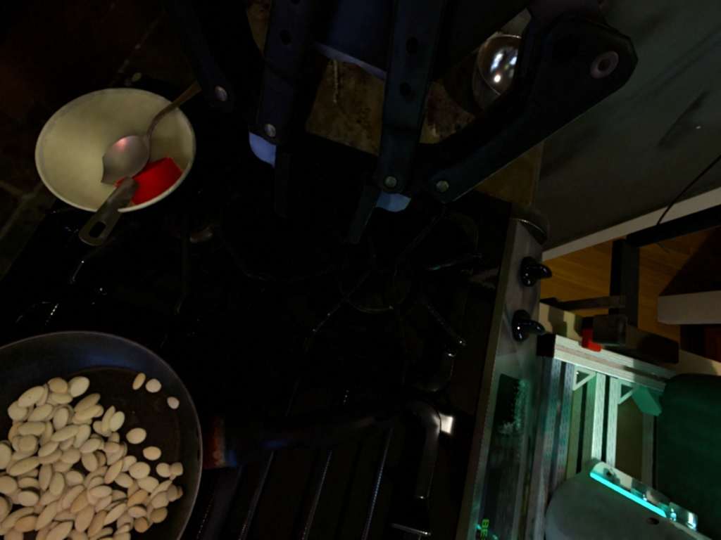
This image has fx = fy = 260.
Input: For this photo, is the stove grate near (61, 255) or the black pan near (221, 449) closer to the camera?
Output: the black pan
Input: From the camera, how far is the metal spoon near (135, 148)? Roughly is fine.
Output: approximately 0.24 m
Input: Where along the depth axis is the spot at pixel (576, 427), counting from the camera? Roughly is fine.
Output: approximately 0.41 m
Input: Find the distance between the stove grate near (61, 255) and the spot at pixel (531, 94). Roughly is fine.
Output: approximately 0.41 m
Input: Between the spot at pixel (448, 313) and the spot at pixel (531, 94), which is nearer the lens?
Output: the spot at pixel (531, 94)
